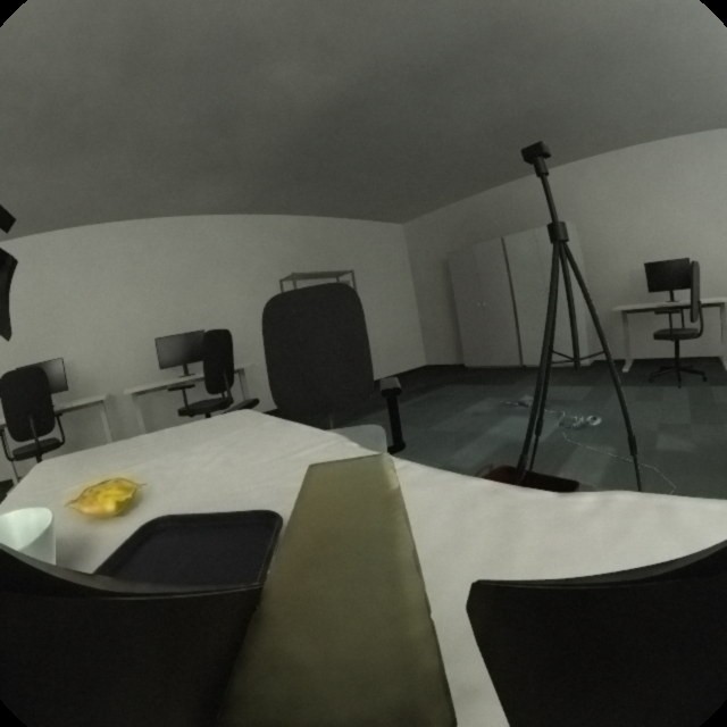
I want to know how far the office chair at (320, 367) is from the camera. Measure in cm. Roughly 143.8 centimetres.
I want to know how far pixel (319, 309) is from the camera. Measure in cm. Roughly 145.0 centimetres.
I want to know how far the yellow snack packet at (109, 494) is from the camera. Measure in cm. Roughly 29.5 centimetres.
I want to know how far pixel (550, 527) is from the camera. Measure in cm. Roughly 20.4 centimetres.
I want to know how far pixel (356, 345) is from the camera. Measure in cm. Roughly 143.3 centimetres.
